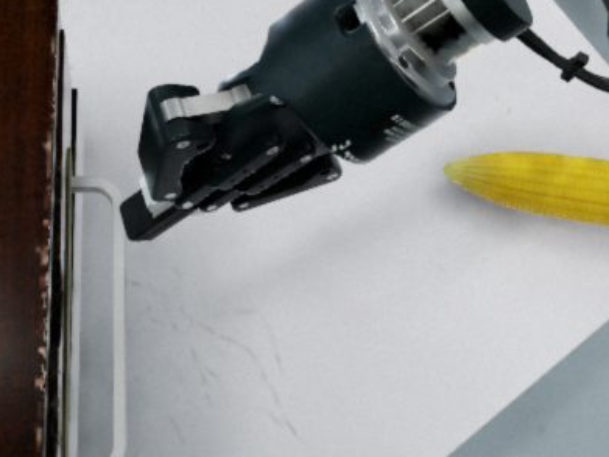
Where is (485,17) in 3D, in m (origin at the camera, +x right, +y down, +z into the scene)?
(0.068, -0.079, 0.317)

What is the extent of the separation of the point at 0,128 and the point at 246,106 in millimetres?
158

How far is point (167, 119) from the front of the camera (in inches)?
13.38

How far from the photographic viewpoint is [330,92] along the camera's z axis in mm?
332

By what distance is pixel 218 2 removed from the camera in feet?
2.30

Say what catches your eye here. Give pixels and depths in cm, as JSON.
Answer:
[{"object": "yellow corn", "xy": [581, 184], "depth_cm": 66.7}]

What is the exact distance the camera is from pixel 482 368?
668 mm

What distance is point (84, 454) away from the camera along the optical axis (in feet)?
1.95

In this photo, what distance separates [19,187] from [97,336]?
0.21m

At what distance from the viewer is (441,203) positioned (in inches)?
27.39

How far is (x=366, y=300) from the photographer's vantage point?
26.10 inches

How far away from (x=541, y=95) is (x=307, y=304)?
0.28 meters

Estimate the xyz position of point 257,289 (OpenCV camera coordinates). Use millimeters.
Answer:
(-36, 45, 648)

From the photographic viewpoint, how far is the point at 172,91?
34.4 centimetres

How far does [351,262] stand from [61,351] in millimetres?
278
